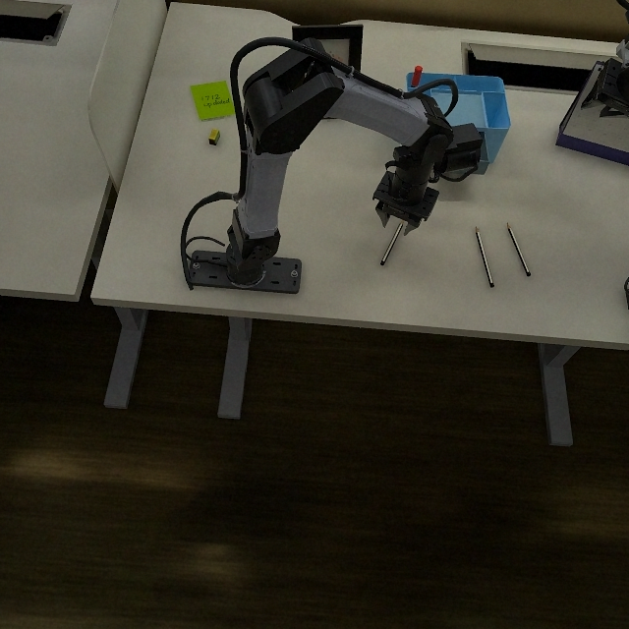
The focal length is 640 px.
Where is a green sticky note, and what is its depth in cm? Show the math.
Pixel: (205, 106)
Edge pixels: (194, 102), (230, 97)
Size in pixels = √((230 - 194)² + (102 - 97)²) = 36 px
Real size ≈ 7.7 cm
Depth = focal length · real size / size in pixels = 640 · 7.7 / 36 = 136.9 cm
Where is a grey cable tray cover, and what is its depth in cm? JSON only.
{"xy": [552, 60], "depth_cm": 142.5}
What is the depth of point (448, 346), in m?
2.170
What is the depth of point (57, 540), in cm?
181.1
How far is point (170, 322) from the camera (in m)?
2.156
